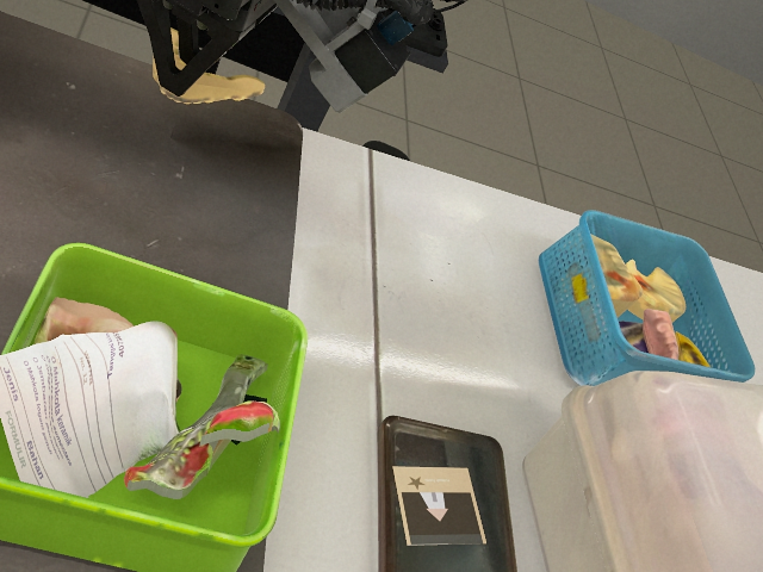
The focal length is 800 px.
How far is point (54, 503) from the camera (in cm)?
34.1
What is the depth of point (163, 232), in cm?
52.3
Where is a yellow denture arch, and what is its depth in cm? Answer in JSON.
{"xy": [235, 91], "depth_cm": 50.1}
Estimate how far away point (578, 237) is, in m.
0.630
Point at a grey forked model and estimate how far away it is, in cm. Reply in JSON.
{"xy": [206, 436], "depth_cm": 34.7}
